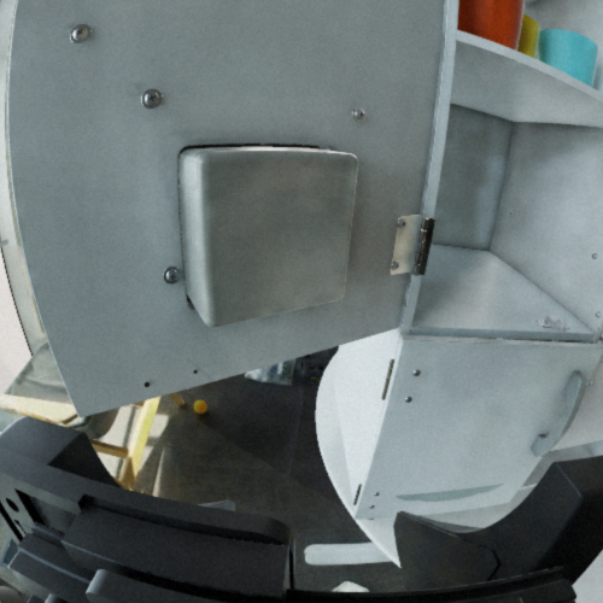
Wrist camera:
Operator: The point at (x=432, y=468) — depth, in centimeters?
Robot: Roughly 35.2 centimeters
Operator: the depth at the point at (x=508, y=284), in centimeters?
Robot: Roughly 40.0 centimeters
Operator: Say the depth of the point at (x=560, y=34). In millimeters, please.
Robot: Roughly 217 millimeters
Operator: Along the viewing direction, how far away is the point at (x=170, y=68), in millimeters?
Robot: Roughly 129 millimeters
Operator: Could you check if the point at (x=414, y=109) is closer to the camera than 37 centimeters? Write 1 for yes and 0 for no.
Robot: 1
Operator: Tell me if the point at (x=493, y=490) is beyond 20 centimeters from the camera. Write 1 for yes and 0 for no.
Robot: 1
